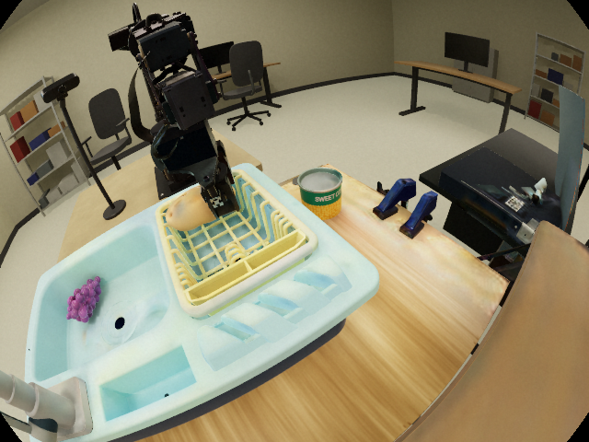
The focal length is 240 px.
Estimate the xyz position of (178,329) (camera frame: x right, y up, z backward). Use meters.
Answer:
(-0.089, -0.083, -0.157)

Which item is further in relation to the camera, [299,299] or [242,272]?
[242,272]

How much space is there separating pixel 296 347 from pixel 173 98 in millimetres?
187

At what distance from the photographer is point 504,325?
109mm

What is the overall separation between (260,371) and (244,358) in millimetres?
14

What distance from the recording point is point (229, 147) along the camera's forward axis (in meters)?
0.67

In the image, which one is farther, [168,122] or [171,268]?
[171,268]

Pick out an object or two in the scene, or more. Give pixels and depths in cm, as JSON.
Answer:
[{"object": "gray faucet", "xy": [78, 384], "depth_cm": 10.6}, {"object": "yellow dish rack", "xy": [254, 266], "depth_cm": 20.8}, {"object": "purple grapes", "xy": [91, 296], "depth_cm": 22.7}]

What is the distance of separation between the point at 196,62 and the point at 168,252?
17.3cm

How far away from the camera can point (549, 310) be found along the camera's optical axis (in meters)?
0.10

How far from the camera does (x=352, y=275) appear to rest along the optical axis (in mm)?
178

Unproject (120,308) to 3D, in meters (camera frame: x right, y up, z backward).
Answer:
(-0.224, -0.113, -0.240)

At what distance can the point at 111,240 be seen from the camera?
0.828 ft

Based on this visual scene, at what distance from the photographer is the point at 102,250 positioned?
0.813ft

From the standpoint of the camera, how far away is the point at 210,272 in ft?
0.83

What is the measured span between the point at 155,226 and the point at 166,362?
6.52 inches

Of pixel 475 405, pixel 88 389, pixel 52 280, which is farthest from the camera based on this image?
pixel 52 280

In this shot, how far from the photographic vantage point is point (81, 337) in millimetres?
203
